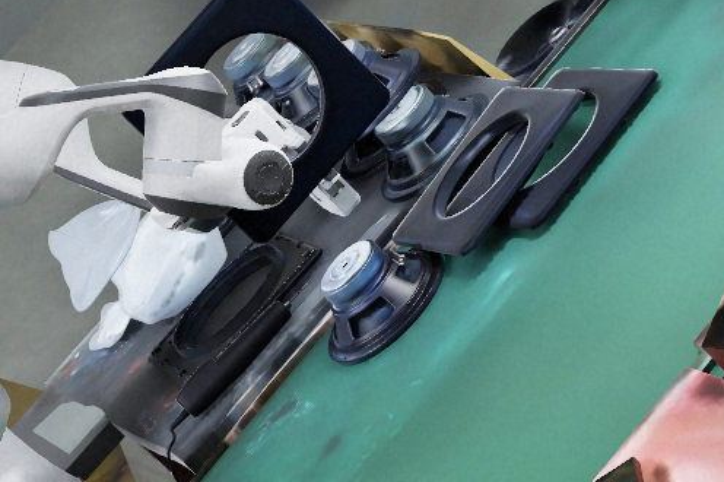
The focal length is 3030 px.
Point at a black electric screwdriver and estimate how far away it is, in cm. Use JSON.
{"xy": [240, 349], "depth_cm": 426.5}
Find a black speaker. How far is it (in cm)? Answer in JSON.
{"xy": [403, 288], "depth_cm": 406.5}
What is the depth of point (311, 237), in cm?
450.0
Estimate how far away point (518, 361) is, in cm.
374.1
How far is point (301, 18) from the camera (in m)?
4.027
